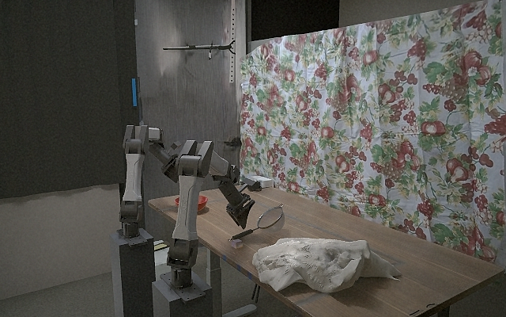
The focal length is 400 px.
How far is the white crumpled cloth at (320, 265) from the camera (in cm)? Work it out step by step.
Actual size ≈ 46.4 cm
Edge pixels: (252, 263), (395, 268)
Size in pixels = √((395 − 252)² + (268 − 263)²) = 143 px
Distance from the camera = focal length × actual size ÷ size in pixels = 400 × 46.4 ÷ 143 = 129.8 cm
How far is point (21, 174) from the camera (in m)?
2.734
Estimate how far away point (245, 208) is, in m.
1.555
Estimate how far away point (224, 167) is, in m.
1.449
